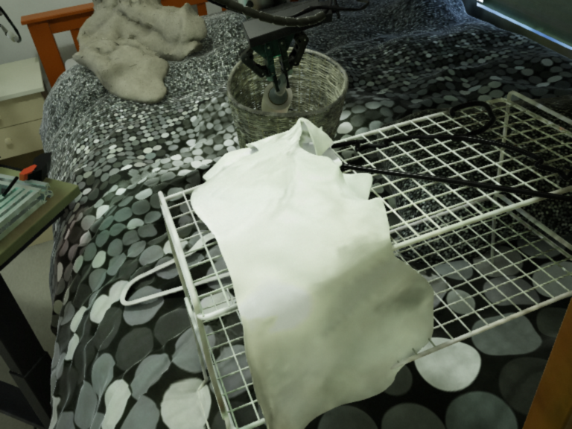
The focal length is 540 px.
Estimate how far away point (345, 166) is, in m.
0.712
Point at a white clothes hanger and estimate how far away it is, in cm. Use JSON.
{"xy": [179, 289], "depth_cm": 104.2}
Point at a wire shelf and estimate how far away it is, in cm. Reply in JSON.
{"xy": [194, 296], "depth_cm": 53.5}
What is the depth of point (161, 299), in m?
1.044
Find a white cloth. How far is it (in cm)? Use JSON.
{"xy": [318, 296], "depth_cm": 54.9}
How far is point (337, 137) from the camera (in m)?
1.448
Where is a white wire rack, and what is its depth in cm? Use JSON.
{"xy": [518, 315], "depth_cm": 72.8}
